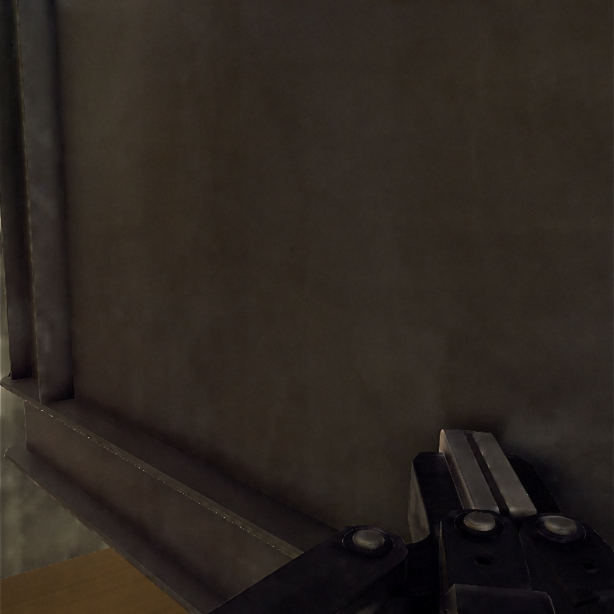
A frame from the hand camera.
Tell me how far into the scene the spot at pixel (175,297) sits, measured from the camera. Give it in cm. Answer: 27.4 cm
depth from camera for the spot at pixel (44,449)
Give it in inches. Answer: 15.6 in
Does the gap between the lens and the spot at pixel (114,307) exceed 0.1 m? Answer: Yes
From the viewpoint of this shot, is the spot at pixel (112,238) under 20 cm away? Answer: No
